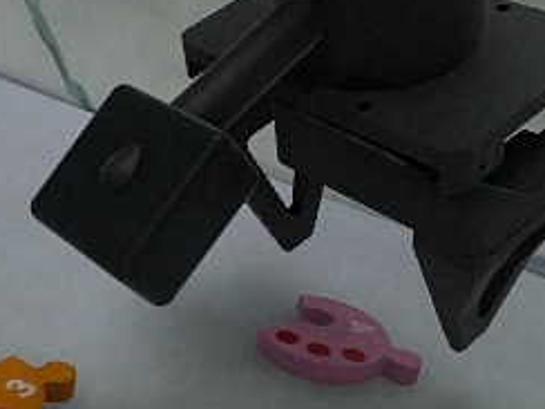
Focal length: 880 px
1. Could you estimate how far the spot at x=88, y=213 is from the camera (inches)? Leave out the unit.
8.1
2. what depth is the spot at x=182, y=139 at
[inches] Leave out the unit.
8.1
3. How far off is the spot at x=161, y=255 from whoever took this picture (inches)? Leave out the unit.
7.9
4. Need depth of the spot at x=242, y=162 from the camera. [inches] Leave out the unit.
8.2
5. distance from camera to the spot at x=445, y=90 (inches)? Leave out the unit.
9.4
6. Where along the depth axis is the spot at x=374, y=3, counting from the camera (inches)? Leave out the unit.
8.9
7. Between the spot at x=374, y=3 and the spot at x=161, y=255, what's the distance (inches)? Leave out the unit.
3.2
8. Please tell me the depth of the spot at x=313, y=32 as seen from the camera. [inches] Leave out the unit.
9.1
